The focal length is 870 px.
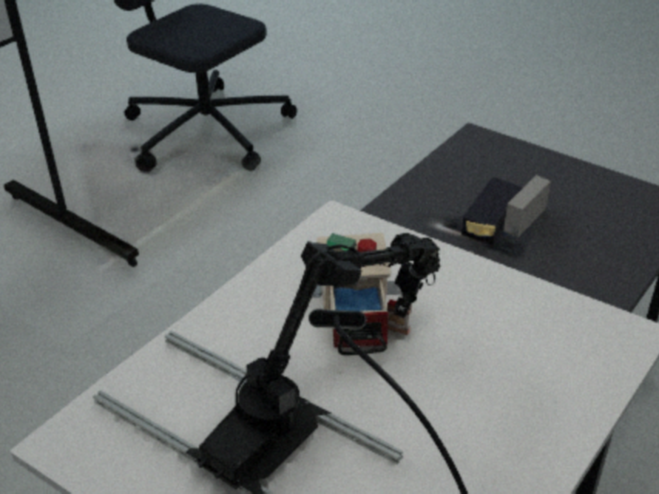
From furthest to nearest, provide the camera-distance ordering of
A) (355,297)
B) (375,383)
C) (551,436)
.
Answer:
(355,297) → (375,383) → (551,436)

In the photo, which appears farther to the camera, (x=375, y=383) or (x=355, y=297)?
(x=355, y=297)

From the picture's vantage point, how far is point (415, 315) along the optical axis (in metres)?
1.930

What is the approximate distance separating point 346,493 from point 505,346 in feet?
1.648

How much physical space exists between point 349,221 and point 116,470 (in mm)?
887

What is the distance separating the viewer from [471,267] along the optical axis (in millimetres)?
2058

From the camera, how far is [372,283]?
6.242 feet

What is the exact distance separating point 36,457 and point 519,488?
896 millimetres

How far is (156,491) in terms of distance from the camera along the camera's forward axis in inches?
61.85

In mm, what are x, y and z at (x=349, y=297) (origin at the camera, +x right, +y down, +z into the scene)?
(44, 109, 1898)

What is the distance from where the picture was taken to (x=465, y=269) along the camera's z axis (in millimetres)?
2054

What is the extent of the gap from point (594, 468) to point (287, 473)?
0.881m

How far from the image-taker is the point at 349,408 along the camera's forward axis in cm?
172.1

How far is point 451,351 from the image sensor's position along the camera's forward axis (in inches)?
72.53

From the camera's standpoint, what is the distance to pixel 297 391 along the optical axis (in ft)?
5.357

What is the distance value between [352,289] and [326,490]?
48.5 centimetres

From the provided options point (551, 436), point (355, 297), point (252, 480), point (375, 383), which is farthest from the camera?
point (355, 297)

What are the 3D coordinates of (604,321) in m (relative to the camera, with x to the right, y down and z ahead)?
(0.597, 0.163, 1.907)

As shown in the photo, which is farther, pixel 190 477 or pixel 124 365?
pixel 124 365

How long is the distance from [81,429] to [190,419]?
212 mm

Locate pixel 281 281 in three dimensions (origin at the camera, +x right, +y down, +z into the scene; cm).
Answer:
(-11.1, 8.1, 202.8)

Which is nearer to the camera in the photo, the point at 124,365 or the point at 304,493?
the point at 304,493

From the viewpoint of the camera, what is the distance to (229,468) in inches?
60.54
